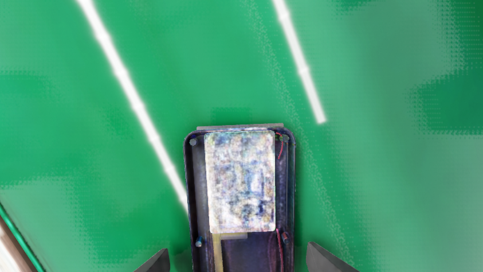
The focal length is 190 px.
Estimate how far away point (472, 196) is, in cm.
10.6
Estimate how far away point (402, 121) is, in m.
0.100
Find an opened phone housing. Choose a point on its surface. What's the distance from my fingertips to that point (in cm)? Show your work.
Where the fingertips would meet: at (237, 254), depth ~ 10.4 cm
Opened phone housing: at (254, 218), depth ~ 9.8 cm
Forward = object depth - fingertip depth = 9.8 - 10.4 = -0.6 cm
Right of the fingertips ~ 0.9 cm
Down from the fingertips ~ -2.2 cm
Total distance = sqrt(forward**2 + right**2 + down**2) = sqrt((-0.6)**2 + 0.9**2 + (-2.2)**2) = 2.5 cm
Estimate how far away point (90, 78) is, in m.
0.096
